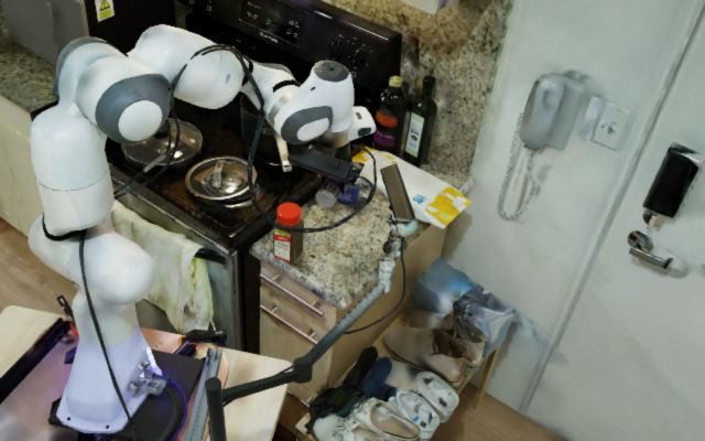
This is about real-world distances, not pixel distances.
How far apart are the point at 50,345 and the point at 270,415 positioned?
510 millimetres

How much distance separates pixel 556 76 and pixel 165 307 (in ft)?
3.841

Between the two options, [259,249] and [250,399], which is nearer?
[250,399]

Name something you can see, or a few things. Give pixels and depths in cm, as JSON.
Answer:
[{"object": "shiny blue-grey package", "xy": [438, 291], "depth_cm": 197.8}, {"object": "clear glass lid", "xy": [215, 184], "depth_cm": 173.0}, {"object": "purple spice bottle", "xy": [335, 189], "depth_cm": 159.7}]

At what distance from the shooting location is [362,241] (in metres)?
1.748

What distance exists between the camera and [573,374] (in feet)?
7.076

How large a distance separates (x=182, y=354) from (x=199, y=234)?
30.9 cm

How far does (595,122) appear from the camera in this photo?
1.675 meters

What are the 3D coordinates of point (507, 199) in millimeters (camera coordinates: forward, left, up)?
(1960, -431, 60)

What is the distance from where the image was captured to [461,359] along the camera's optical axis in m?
1.847

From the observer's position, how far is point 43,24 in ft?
7.004

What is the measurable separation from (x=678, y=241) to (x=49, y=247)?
4.602 ft

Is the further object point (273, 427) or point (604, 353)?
point (604, 353)

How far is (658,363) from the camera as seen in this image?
76.23 inches

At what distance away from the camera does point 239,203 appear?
1.727 metres

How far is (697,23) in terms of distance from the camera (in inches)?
56.07

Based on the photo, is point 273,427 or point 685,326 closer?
point 273,427

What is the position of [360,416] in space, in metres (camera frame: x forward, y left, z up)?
(1.773, -0.021, -0.493)
